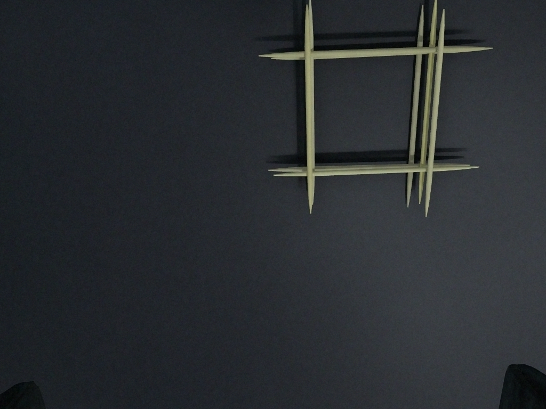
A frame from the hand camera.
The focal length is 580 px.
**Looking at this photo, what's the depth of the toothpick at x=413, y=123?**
6.8 in

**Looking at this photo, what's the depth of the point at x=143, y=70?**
6.6 in

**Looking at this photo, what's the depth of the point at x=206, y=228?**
7.5 in

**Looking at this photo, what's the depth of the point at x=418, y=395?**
8.8 in

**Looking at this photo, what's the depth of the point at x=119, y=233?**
7.5 in

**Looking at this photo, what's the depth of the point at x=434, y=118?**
6.5 in

